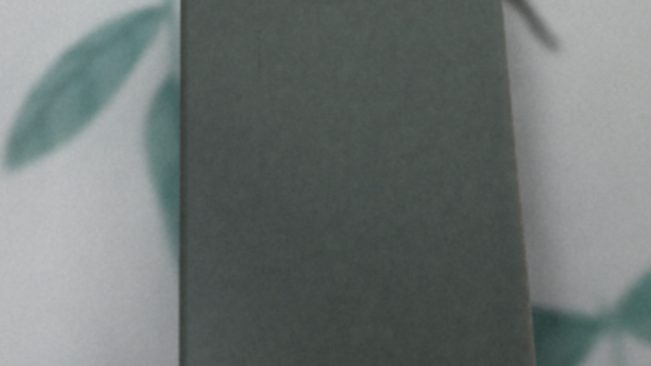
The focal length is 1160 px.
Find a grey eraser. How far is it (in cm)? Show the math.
Position in the image: (358, 294)
Endpoints: (180, 185), (518, 185)
Apparent size = 518 - 180 = 338 px
Actual size ≈ 4.5 cm
Distance from the camera = focal length * actual size / apparent size = 1160 * 4.5 / 338 = 15.4 cm
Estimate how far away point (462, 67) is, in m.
0.158
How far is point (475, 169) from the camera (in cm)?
15.4
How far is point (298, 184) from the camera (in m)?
0.155
